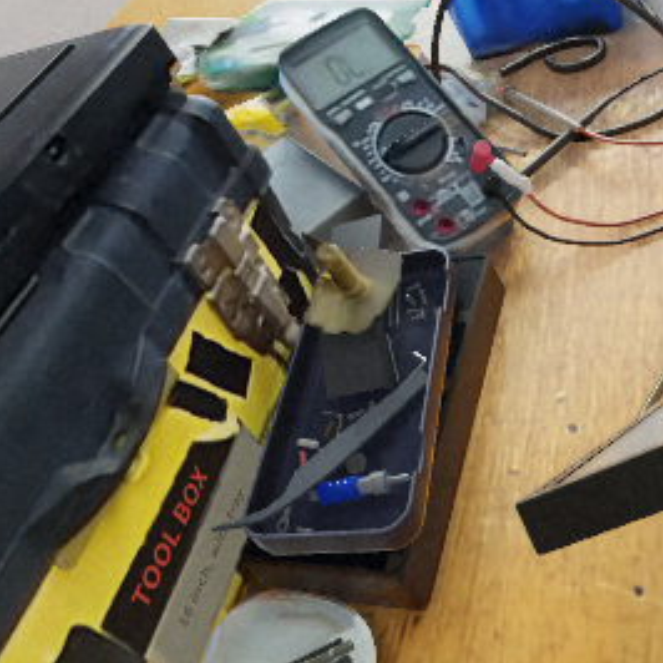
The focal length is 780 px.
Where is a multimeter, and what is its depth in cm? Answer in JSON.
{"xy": [377, 125], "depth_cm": 49.1}
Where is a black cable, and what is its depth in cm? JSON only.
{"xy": [434, 53], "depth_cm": 62.9}
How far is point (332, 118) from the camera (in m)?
0.491
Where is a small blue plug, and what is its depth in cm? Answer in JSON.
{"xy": [322, 492], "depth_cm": 35.3}
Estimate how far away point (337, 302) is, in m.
0.404
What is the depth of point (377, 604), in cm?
35.1
